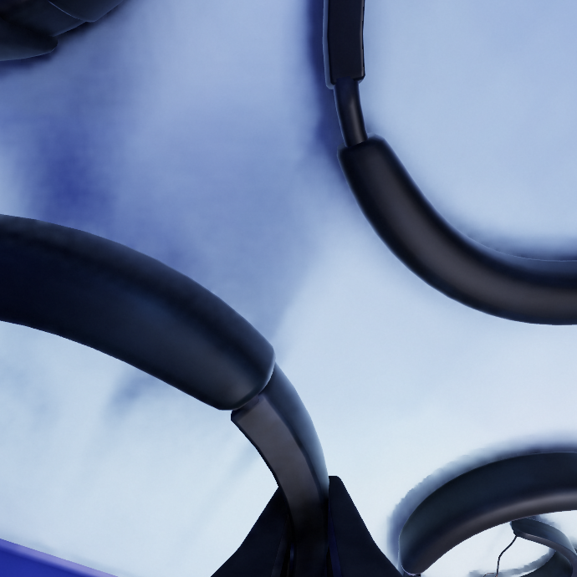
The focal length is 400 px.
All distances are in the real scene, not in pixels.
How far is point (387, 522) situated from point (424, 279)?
16.2cm

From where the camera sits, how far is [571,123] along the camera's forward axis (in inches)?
5.24

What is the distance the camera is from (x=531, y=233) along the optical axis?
14.6cm

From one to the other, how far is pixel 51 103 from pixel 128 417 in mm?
129

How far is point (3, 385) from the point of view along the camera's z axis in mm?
194

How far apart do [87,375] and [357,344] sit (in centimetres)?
12.2

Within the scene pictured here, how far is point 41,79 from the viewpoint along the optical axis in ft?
0.479

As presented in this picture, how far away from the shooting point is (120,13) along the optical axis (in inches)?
5.40

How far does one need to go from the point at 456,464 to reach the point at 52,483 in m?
0.217

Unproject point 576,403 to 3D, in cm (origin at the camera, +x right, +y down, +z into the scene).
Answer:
(13.7, 5.6, 17.1)

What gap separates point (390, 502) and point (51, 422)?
7.07 inches

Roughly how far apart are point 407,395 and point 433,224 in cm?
8.9

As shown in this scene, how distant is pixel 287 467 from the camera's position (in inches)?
3.27

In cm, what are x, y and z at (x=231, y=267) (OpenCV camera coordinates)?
(-2.0, -0.5, 16.2)

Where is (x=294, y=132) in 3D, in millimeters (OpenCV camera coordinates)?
(4, -48, 143)

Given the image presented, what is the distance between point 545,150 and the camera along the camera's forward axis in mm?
136

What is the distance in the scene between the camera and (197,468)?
0.206 meters

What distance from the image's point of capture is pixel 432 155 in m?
0.141
